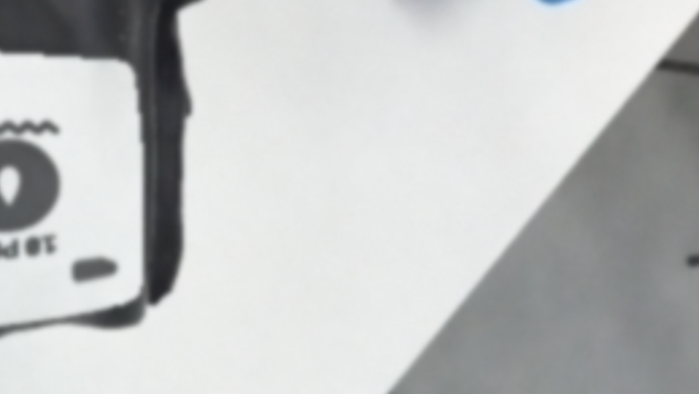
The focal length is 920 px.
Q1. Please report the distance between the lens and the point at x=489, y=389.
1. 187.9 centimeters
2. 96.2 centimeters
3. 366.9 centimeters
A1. 1

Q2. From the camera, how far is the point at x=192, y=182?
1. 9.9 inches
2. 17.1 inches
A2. 2

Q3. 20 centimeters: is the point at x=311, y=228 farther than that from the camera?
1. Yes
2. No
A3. 1

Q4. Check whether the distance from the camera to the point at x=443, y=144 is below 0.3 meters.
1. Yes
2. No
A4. 2

